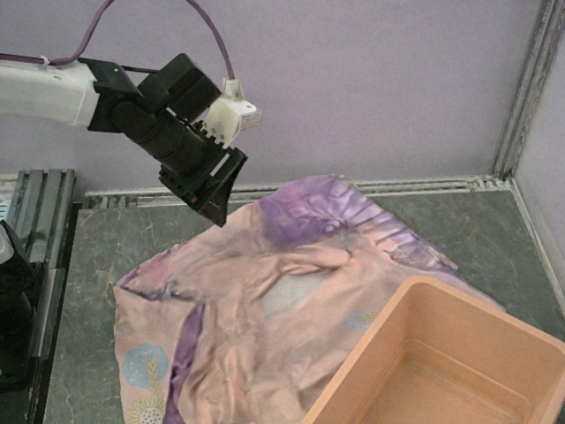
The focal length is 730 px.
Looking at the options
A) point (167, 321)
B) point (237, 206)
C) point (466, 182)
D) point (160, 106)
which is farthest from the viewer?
point (466, 182)

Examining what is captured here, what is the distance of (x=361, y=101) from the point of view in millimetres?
1171

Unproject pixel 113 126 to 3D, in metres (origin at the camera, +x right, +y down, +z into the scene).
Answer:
(-0.193, -0.097, 0.832)

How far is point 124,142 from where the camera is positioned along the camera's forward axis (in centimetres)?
120.1

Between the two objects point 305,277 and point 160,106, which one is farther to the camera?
point 305,277

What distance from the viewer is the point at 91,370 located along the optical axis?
3.168 feet

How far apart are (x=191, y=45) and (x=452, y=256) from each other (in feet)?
1.660

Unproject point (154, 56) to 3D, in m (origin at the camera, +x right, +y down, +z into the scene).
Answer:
(-0.190, -0.232, 1.084)

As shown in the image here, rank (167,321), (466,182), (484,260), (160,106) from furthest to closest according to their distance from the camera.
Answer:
(466,182) → (484,260) → (167,321) → (160,106)

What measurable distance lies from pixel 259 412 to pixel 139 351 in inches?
7.40

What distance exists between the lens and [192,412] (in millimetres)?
919

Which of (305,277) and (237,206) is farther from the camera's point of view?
(237,206)

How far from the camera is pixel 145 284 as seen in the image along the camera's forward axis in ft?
3.478

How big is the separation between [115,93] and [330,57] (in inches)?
16.21

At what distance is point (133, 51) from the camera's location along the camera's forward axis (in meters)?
1.076

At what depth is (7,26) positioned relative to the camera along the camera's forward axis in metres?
1.033

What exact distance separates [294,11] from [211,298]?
429 mm

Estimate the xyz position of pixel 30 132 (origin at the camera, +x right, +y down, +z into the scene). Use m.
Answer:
(-0.406, -0.129, 1.172)

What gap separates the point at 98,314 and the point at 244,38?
45.2 centimetres

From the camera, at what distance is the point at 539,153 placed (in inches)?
46.20

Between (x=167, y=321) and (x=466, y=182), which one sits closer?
(x=167, y=321)

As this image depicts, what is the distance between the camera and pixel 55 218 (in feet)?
3.819

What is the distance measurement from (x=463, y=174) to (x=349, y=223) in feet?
0.925
